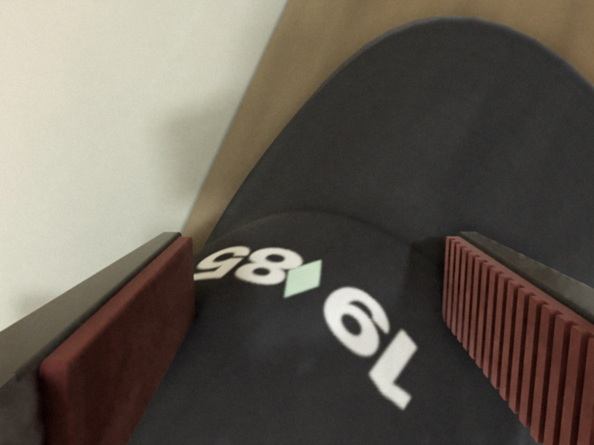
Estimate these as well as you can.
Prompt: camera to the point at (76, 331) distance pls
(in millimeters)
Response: Depth: 65 mm.

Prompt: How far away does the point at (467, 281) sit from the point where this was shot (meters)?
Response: Depth: 0.108 m.

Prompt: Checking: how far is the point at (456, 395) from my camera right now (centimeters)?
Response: The depth is 11.5 cm.

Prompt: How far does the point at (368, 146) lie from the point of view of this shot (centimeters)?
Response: Looks like 16.2 cm.

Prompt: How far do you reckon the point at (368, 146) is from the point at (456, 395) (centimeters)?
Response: Straight line: 8.0 cm.

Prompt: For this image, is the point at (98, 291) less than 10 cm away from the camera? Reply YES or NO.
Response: YES.

